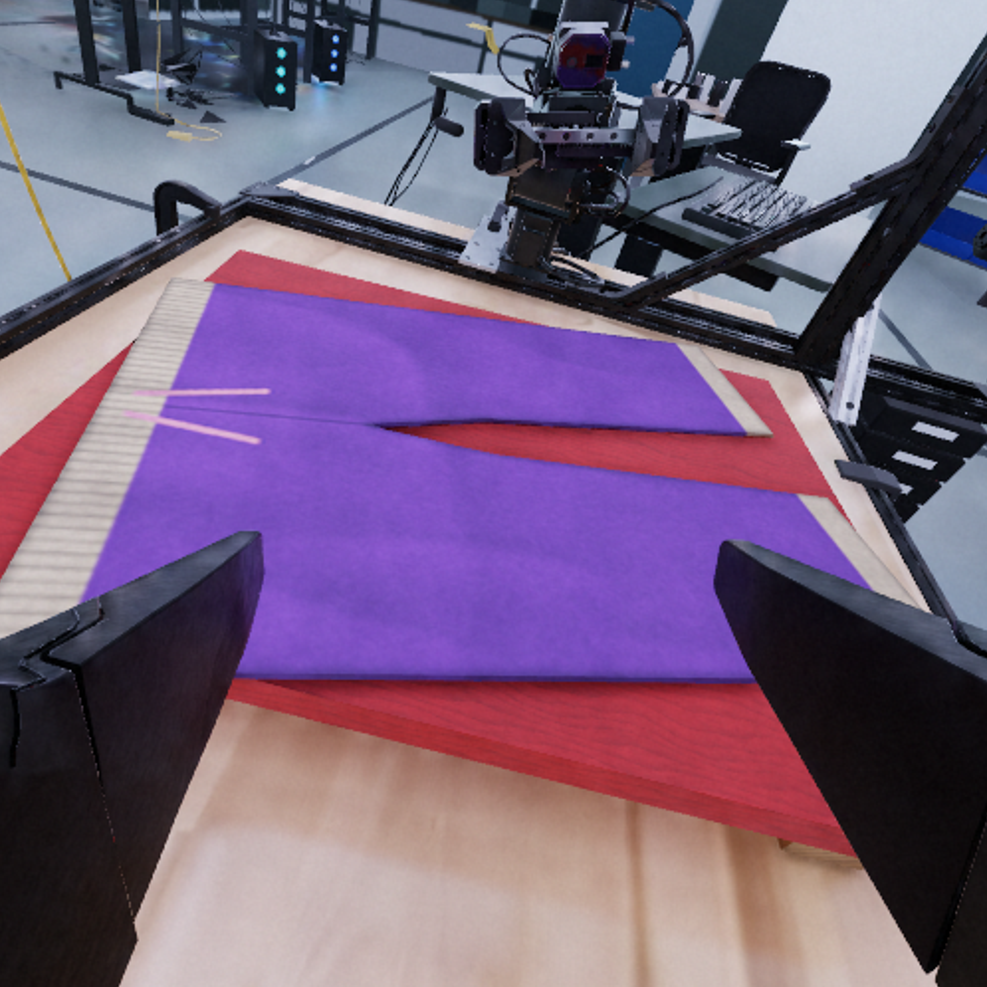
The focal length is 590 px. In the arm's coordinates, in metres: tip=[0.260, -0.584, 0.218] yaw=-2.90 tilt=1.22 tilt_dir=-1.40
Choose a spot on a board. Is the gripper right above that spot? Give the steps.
Board: at (585, 746)
Going straight down, the gripper lands at: (358, 893)
Error right in the image ≈ 0.075 m
Error up in the image ≈ 0.034 m
Image right, in the arm's axes = (cos(yaw), sin(yaw)) = (cos(-2.90), sin(-2.90)) = (-0.971, -0.239)
Image up, in the arm's axes = (-sin(yaw), cos(yaw)) = (0.239, -0.971)
Move = error right * image right + error up * image up = 0.075 * (-0.971, -0.239) + 0.034 * (0.239, -0.971) = (-0.065, -0.051) m
New position = tip + move = (0.260, -0.584) + (-0.065, -0.051) = (0.195, -0.635) m
Distance to move = sqrt((-0.065)^2 + (-0.051)^2) = 0.083 m
Lined up (within 0.02 m)? 0.083 >= 0.02, so no
